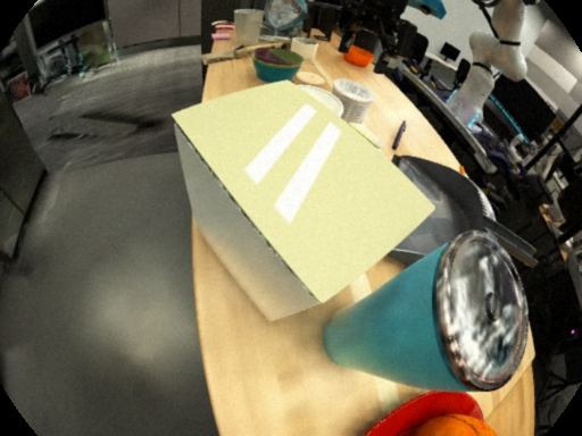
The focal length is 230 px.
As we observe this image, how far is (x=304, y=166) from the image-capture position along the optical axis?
0.398 ft

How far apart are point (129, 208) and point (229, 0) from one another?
1417 millimetres

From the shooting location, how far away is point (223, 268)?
24.3 cm

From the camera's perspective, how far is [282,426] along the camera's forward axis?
16.5cm

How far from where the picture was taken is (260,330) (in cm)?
21.7

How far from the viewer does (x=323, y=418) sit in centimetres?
17.5

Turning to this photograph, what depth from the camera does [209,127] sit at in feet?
0.413

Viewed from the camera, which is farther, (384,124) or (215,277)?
(384,124)

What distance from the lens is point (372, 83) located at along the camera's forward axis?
1.937 ft

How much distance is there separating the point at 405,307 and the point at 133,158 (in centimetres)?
195.7

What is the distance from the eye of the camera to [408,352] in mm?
87

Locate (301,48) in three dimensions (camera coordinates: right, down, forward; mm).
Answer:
(32, -503, 554)

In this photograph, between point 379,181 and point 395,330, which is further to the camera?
point 379,181

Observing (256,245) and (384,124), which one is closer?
(256,245)

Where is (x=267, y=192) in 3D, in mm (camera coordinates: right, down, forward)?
(-11, -12, 108)

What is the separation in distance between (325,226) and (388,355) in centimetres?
8.1

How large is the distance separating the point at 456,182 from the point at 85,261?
1755 mm
